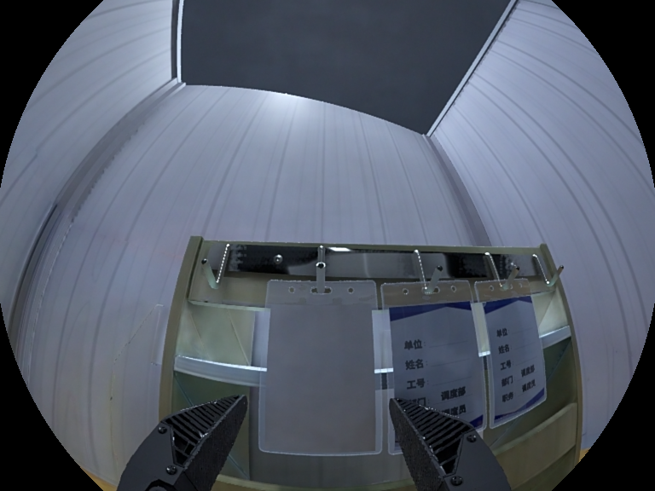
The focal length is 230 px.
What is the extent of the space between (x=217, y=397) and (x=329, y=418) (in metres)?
0.15

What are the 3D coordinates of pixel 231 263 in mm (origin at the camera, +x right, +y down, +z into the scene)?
(-77, 15, 173)

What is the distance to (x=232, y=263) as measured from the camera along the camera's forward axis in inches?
6.80

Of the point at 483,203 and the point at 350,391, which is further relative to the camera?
the point at 483,203

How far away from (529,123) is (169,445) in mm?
901

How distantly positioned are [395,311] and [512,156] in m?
0.73

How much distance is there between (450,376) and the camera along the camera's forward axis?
117 mm

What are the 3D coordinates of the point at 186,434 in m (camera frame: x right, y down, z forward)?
(-0.062, 0.083, 0.062)

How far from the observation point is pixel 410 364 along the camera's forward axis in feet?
0.41

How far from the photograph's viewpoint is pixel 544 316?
0.584ft

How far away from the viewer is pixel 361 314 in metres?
0.14

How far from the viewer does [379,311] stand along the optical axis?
16.7 centimetres

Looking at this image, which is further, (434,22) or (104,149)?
(434,22)

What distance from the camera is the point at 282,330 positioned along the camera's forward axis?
0.14 m

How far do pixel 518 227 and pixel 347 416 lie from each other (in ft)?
2.22

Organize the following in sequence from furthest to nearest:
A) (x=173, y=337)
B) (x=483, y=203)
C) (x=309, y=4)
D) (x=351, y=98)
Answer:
1. (x=351, y=98)
2. (x=309, y=4)
3. (x=483, y=203)
4. (x=173, y=337)

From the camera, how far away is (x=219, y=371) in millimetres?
128
